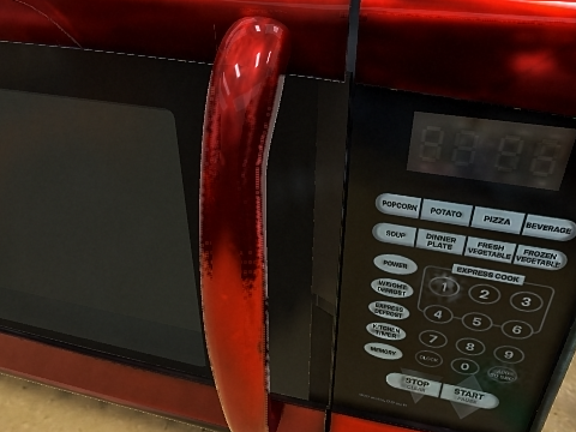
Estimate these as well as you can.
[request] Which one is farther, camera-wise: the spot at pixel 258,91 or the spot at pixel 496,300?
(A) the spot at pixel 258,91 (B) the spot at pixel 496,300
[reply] B
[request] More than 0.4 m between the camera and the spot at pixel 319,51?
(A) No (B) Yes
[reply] A
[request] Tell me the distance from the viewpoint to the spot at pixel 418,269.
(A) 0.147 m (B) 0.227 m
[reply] B
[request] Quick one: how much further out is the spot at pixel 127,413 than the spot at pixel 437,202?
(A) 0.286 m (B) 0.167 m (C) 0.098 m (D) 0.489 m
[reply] B
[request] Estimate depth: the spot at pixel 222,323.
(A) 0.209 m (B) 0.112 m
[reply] A
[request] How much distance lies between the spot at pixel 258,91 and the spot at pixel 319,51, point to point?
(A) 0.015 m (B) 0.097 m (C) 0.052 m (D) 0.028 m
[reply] D
